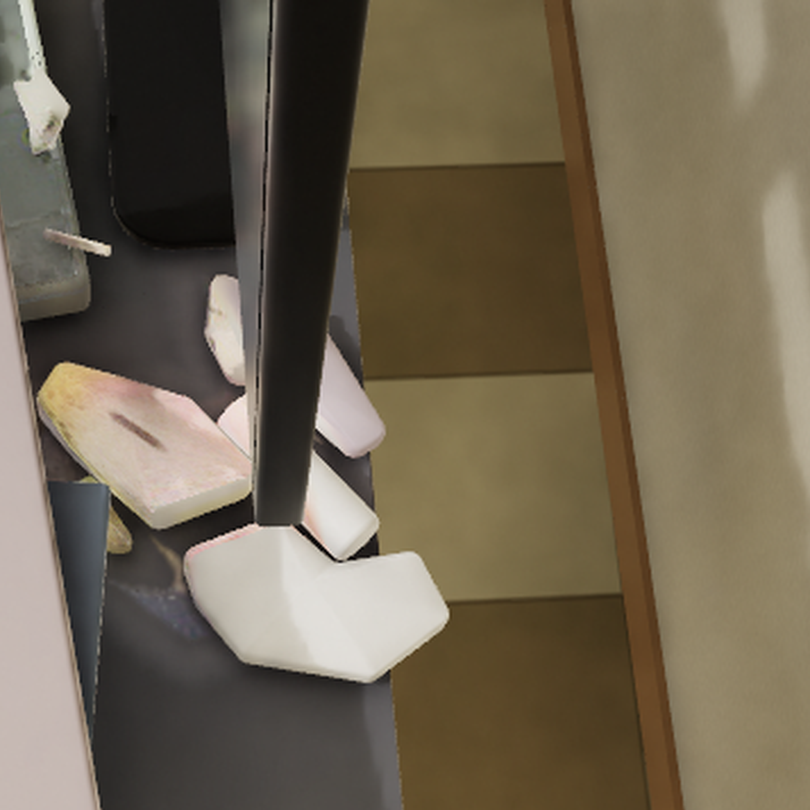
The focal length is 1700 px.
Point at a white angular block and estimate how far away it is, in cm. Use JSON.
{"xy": [343, 622], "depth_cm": 66.9}
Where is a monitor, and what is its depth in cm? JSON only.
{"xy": [268, 157], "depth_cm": 35.9}
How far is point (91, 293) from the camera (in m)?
0.733
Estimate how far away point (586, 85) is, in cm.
154.8
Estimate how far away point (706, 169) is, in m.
1.210
